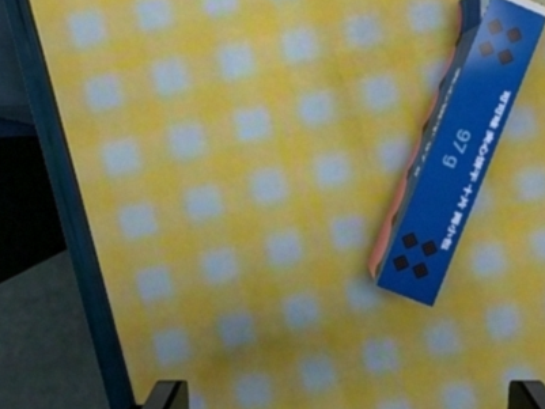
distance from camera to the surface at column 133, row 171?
about 35.6 cm
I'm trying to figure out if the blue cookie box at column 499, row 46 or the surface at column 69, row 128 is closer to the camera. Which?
the blue cookie box at column 499, row 46
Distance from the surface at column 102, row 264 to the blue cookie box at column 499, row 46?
about 36.6 cm
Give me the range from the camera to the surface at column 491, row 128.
about 27.7 cm
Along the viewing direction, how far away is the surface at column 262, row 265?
about 36.2 cm
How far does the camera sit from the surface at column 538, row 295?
about 34.5 cm
